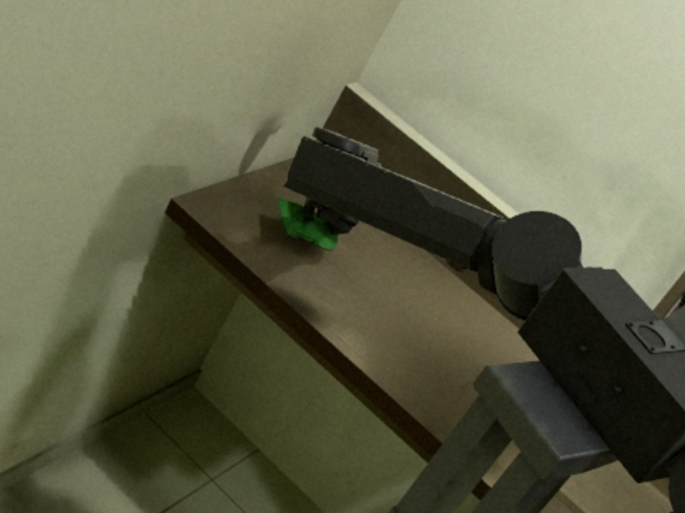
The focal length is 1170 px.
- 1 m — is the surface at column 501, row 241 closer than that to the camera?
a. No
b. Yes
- a
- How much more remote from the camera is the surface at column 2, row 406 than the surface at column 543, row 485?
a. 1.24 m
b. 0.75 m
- b
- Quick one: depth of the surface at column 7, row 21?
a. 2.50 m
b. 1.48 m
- b
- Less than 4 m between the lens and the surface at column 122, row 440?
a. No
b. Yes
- b
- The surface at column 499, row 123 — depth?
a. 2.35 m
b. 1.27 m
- a
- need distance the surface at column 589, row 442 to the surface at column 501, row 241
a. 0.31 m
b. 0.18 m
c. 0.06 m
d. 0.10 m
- a
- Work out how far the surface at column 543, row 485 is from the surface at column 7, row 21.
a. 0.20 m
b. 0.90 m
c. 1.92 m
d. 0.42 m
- b
